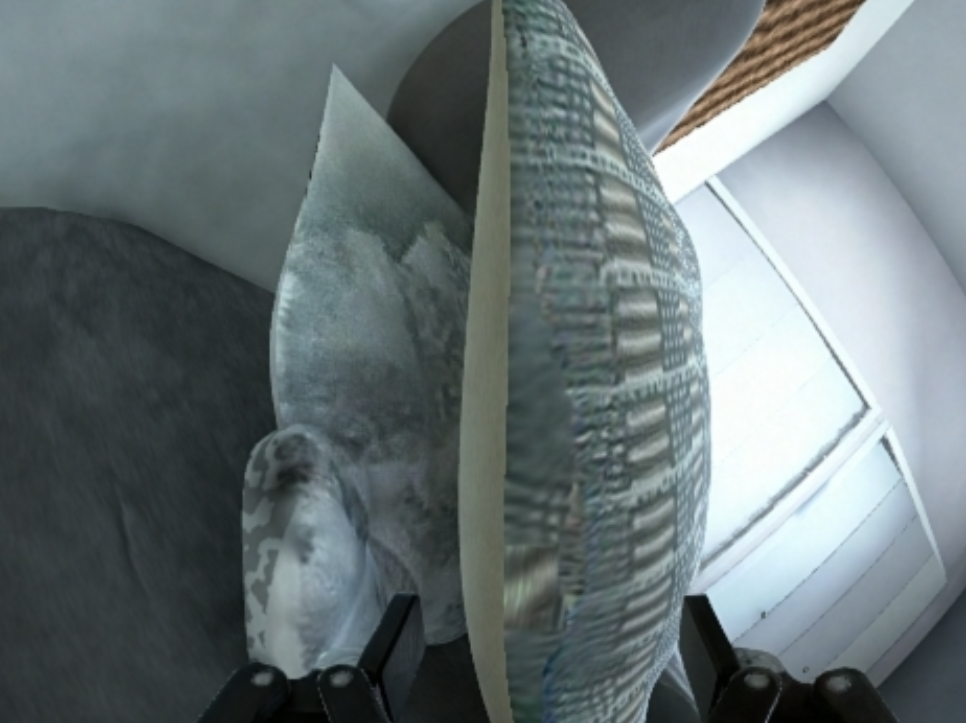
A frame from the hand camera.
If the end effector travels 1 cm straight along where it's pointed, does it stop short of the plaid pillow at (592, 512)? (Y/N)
Y.
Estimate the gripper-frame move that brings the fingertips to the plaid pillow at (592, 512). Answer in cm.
Right by 1.4 cm, up by 2.3 cm, forward by 2.4 cm.
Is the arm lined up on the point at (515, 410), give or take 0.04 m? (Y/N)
N.
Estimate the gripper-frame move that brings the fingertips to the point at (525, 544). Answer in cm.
Left by 0.9 cm, up by 1.3 cm, forward by 2.0 cm.
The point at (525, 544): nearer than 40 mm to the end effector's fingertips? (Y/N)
Y.
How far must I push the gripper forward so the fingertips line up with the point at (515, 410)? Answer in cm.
About 1.9 cm.
